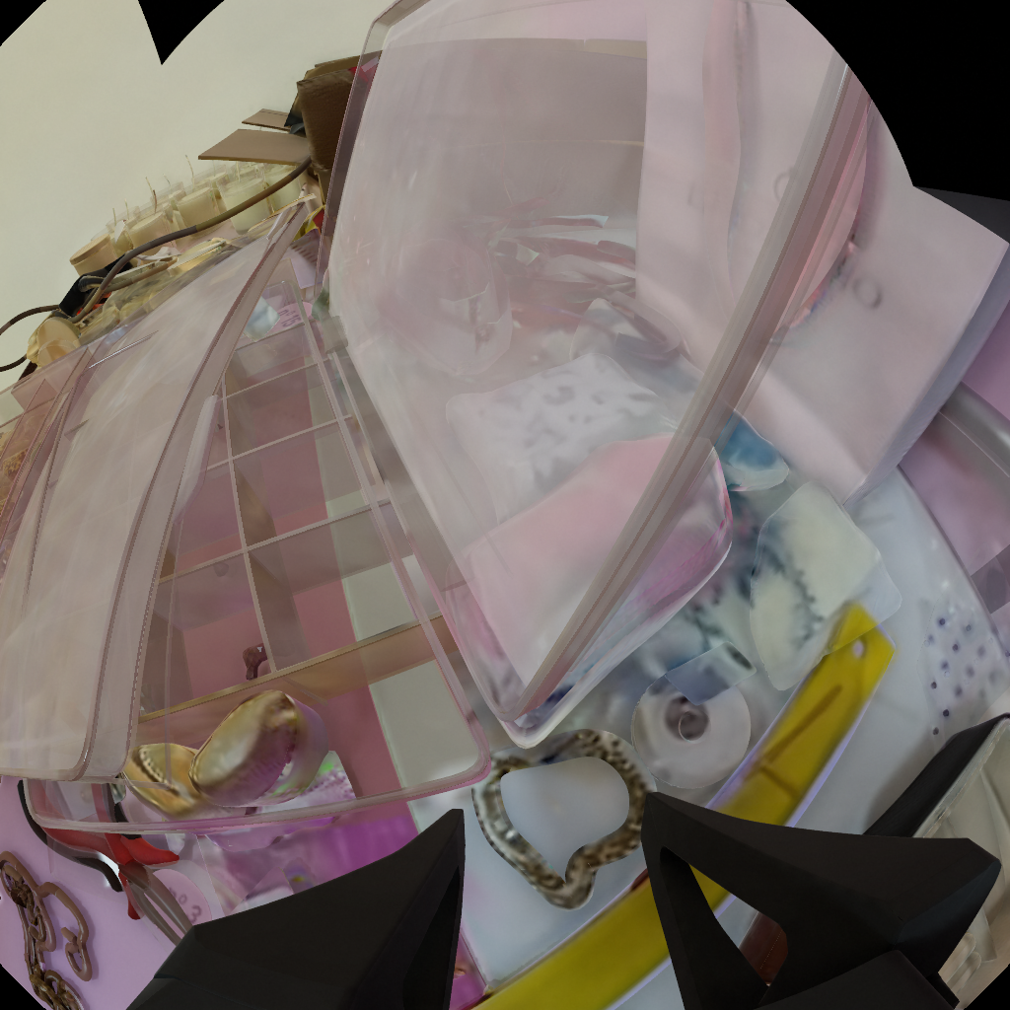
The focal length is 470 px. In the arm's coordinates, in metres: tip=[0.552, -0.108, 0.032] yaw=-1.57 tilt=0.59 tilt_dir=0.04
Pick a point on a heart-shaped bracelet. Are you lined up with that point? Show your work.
Heart-shaped bracelet: at (505, 843)
Going straight down, the gripper lands at: (544, 817)
Offset right in the image ≈ -0.012 m
Offset up in the image ≈ -0.008 m
Image right, in the arm's axes = (cos(yaw), sin(yaw)) = (cos(-1.57), sin(-1.57)) = (0.001, -1.000)
Image up, in the arm's axes = (-sin(yaw), cos(yaw)) = (1.000, 0.001)
Move = offset right · image right + offset up · image up = -0.012 · (0.001, -1.000) + (-0.008) · (1.000, 0.001) = (-0.008, 0.012) m
Target = tip + move = (0.552, -0.108) + (-0.008, 0.012) = (0.544, -0.096) m
Length of the move = √((-0.008)² + 0.012²) = 0.014 m
Lined up (within 0.02 m)? 0.014 < 0.02, so yes
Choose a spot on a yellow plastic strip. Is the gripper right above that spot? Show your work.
Yellow plastic strip: at (768, 777)
Going straight down, the gripper lands at: (544, 817)
Offset right in the image ≈ 0.075 m
Offset up in the image ≈ 0.004 m
Image right, in the arm's axes = (cos(yaw), sin(yaw)) = (cos(-1.57), sin(-1.57)) = (0.001, -1.000)
Image up, in the arm's axes = (-sin(yaw), cos(yaw)) = (1.000, 0.001)
Move = offset right · image right + offset up · image up = 0.075 · (0.001, -1.000) + 0.004 · (1.000, 0.001) = (0.004, -0.075) m
Target = tip + move = (0.552, -0.108) + (0.004, -0.075) = (0.556, -0.183) m
Length of the move = √(0.004² + (-0.075)²) = 0.075 m
Lined up (within 0.02 m)? 0.075 ≥ 0.02, so no
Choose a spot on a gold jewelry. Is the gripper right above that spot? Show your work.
Gold jewelry: at (291, 749)
Going straight down, the gripper lands at: (544, 817)
Offset right in the image ≈ -0.070 m
Offset up in the image ≈ 0.016 m
Image right, in the arm's axes = (cos(yaw), sin(yaw)) = (cos(-1.57), sin(-1.57)) = (0.001, -1.000)
Image up, in the arm's axes = (-sin(yaw), cos(yaw)) = (1.000, 0.001)
Move = offset right · image right + offset up · image up = -0.070 · (0.001, -1.000) + 0.016 · (1.000, 0.001) = (0.016, 0.070) m
Target = tip + move = (0.552, -0.108) + (0.016, 0.070) = (0.568, -0.038) m
Length of the move = √(0.016² + 0.070²) = 0.072 m
Lined up (within 0.02 m)? 0.072 ≥ 0.02, so no
